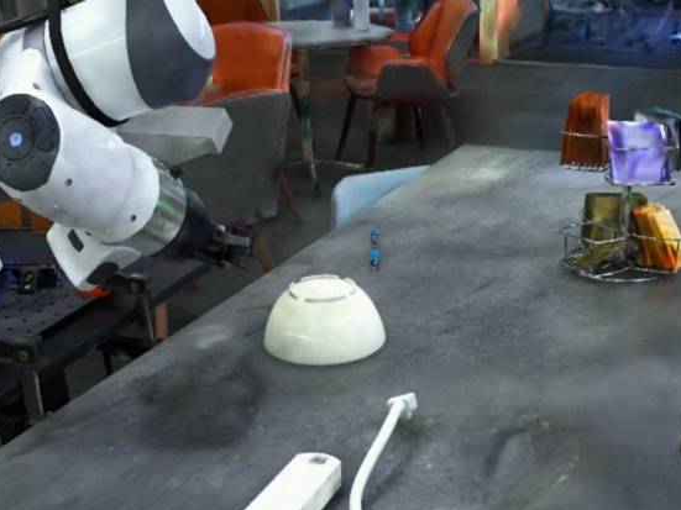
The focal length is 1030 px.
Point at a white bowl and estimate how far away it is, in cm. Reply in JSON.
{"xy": [304, 327], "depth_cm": 106.0}
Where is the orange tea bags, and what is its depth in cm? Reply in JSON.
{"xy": [590, 108], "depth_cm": 125.0}
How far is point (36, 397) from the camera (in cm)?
105.6
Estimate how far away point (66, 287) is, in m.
1.266
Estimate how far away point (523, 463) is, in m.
0.882
